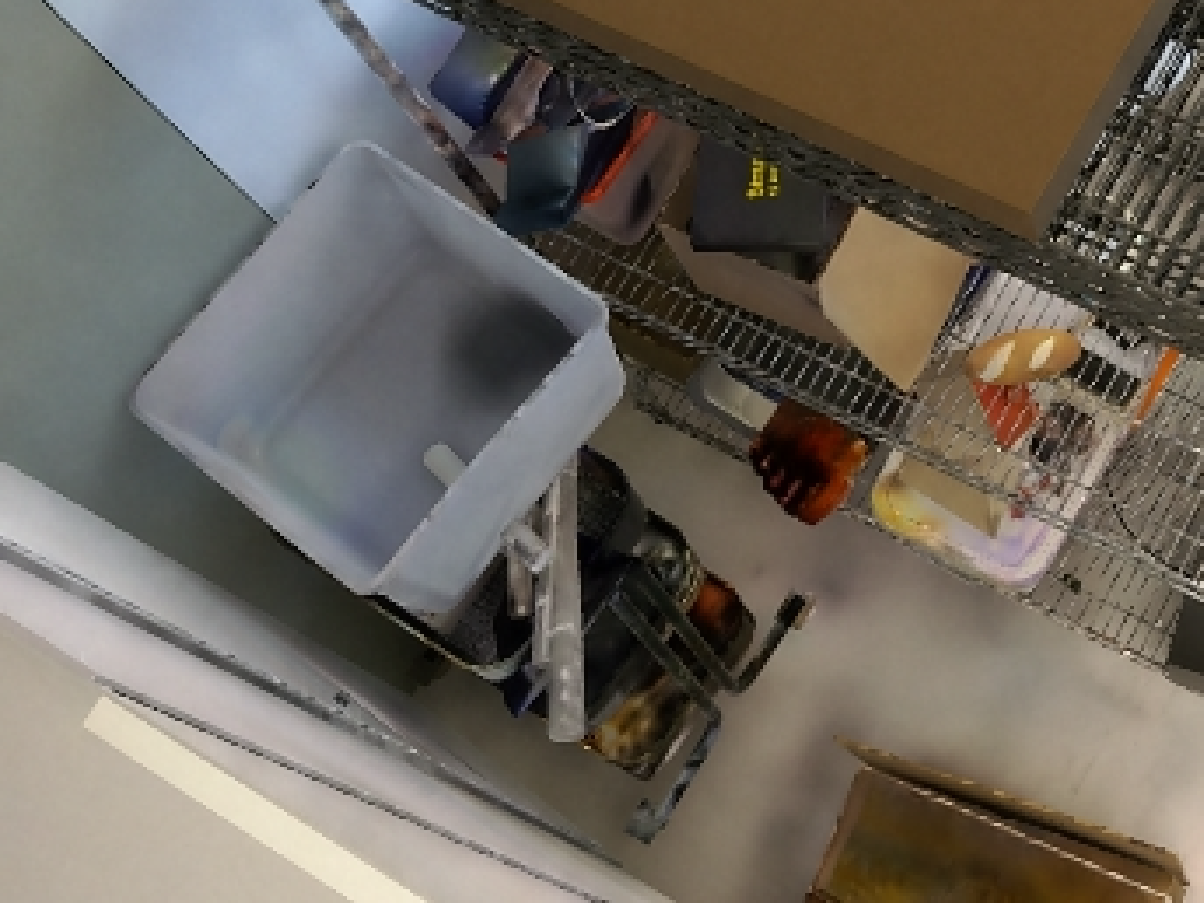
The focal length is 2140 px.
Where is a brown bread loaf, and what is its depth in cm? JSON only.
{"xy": [1006, 362], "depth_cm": 261.3}
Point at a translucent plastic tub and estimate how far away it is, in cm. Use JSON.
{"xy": [327, 393], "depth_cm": 268.0}
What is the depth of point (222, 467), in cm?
246.5
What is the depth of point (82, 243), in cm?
230.1
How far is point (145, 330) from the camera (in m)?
2.451
